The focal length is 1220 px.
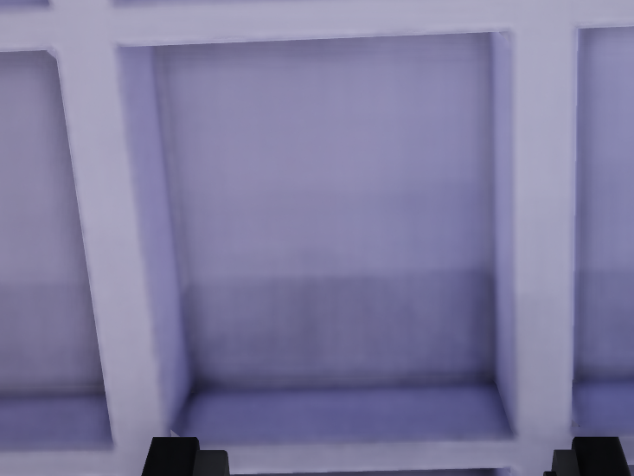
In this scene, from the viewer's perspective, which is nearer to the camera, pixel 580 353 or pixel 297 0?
pixel 297 0

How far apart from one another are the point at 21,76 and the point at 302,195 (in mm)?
40

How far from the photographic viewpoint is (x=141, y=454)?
16.7cm

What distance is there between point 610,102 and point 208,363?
67 mm

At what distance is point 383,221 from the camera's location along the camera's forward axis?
0.165m

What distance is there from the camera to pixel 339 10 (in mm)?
142

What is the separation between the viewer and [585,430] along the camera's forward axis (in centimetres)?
16.2

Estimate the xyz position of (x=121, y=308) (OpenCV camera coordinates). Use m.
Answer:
(-0.025, 0.009, 0.159)

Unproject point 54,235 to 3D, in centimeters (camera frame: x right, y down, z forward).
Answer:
(-3.6, 0.0, 16.9)

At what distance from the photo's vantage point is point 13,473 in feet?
0.558

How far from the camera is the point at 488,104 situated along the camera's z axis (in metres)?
0.158

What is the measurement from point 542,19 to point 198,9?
0.132 ft

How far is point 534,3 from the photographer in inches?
5.52

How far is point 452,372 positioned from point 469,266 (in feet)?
0.055

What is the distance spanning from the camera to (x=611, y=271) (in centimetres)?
16.6

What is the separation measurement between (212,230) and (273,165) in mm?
13

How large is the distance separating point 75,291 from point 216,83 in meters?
0.037

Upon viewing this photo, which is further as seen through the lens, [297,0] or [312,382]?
[312,382]

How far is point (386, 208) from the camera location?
16.5cm

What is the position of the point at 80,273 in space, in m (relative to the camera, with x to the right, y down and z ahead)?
(-0.033, 0.005, 0.171)
